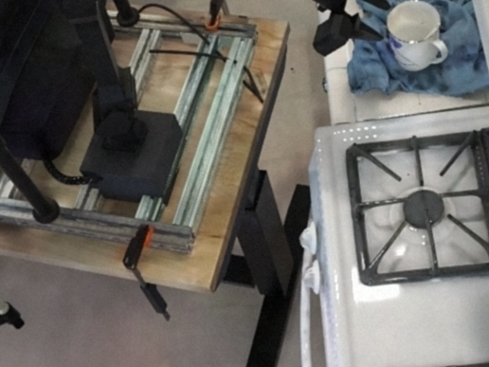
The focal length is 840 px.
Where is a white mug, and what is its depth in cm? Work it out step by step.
Position in the image: (425, 52)
Endpoints: (408, 0), (423, 68)
Apparent span = sqrt((423 - 408)^2 + (68 - 0)^2) = 70 px
Real span: about 11.9 cm
Depth = focal length * real span / apparent span = 840 * 11.9 / 70 = 142.8 cm
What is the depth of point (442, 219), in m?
1.358
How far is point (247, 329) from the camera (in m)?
2.270
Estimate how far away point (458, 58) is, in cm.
145.2
